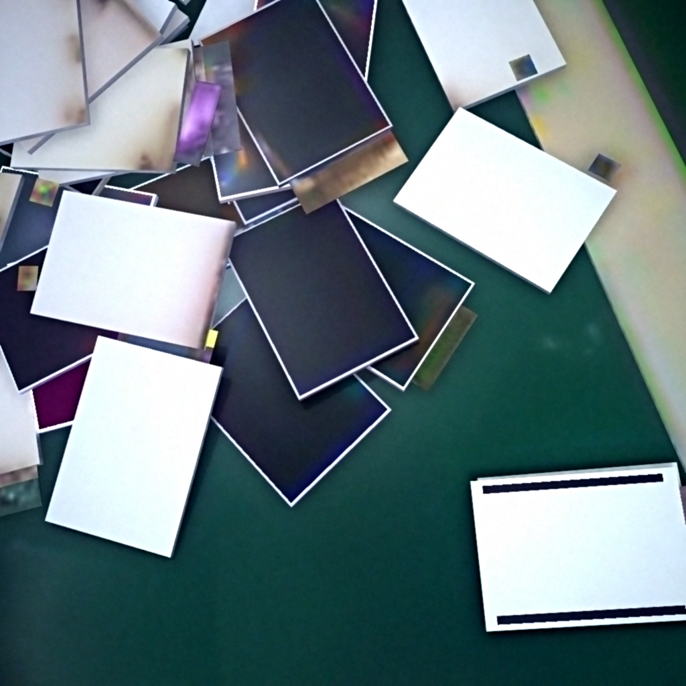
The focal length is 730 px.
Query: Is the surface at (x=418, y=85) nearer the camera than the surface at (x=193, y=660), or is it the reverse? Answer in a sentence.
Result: The surface at (x=193, y=660) is the nearer one.
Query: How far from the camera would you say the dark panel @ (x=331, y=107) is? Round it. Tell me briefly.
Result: About 26 cm from the camera.
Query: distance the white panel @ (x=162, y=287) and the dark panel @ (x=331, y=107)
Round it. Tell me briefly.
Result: Roughly 9 cm.
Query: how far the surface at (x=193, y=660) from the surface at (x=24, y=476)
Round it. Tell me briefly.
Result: Estimated: 8 cm.
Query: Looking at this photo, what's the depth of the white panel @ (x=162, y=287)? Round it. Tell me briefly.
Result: About 25 cm.
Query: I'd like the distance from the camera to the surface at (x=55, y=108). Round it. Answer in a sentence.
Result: The surface at (x=55, y=108) sits about 25 cm away.
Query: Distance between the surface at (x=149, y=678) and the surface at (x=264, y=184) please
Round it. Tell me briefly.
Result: About 17 cm, straight-line.
